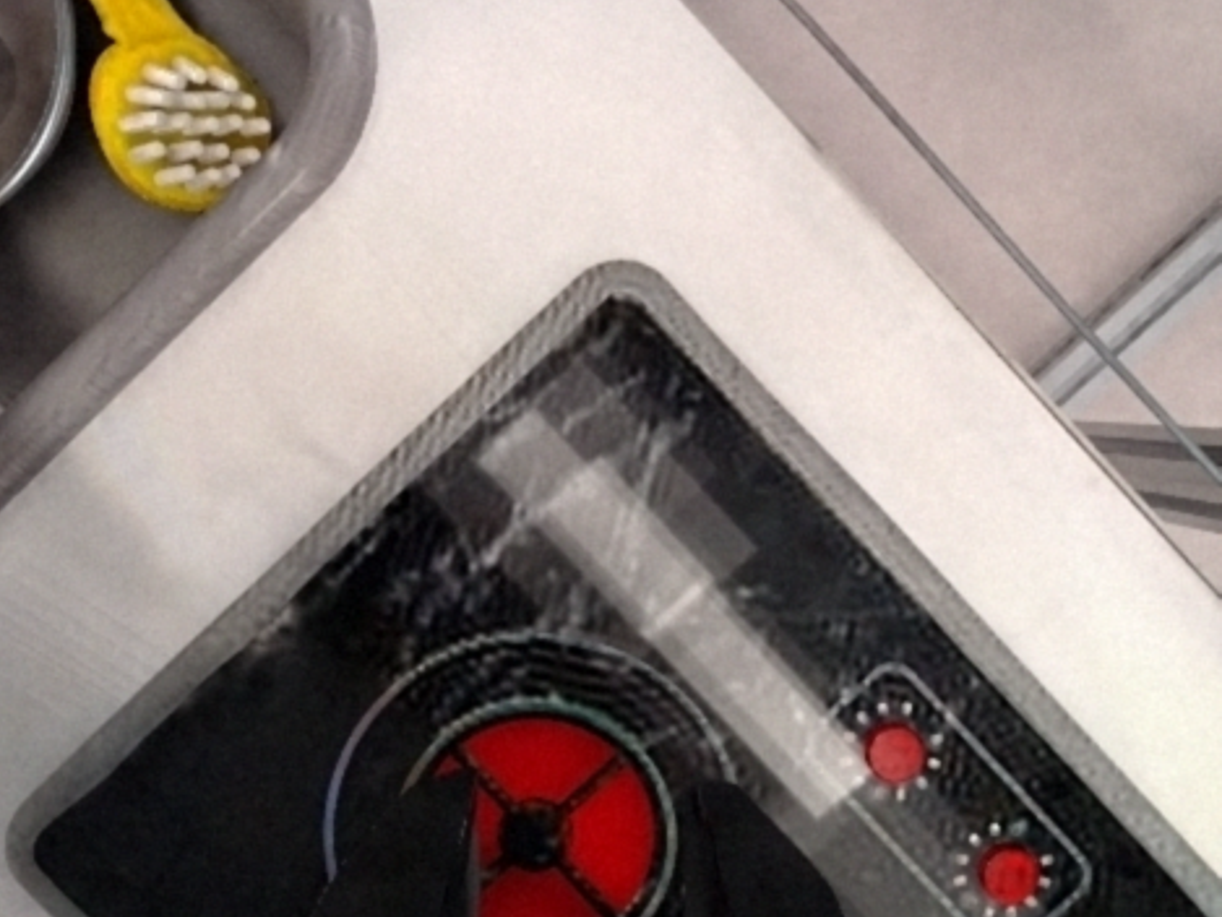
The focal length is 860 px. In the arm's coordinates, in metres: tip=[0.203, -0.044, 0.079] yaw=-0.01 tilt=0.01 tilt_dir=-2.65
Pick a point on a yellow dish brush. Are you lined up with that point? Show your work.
Yellow dish brush: at (191, 131)
Where the gripper would land: (573, 744)
Offset right in the picture ≈ -0.094 m
Offset up in the picture ≈ 0.141 m
Picture right, in the arm's axes = (cos(yaw), sin(yaw)) = (cos(-0.01), sin(-0.01)) = (1.000, -0.010)
Picture up, in the arm's axes = (-sin(yaw), cos(yaw)) = (0.010, 1.000)
Move = offset right · picture right + offset up · picture up = -0.094 · (1.000, -0.010) + 0.141 · (0.010, 1.000) = (-0.093, 0.142) m
Goal = tip + move = (0.203, -0.044) + (-0.093, 0.142) = (0.110, 0.098) m
Length of the move = √((-0.093)² + 0.142²) = 0.170 m
Lined up (within 0.02 m)? 0.170 ≥ 0.02, so no
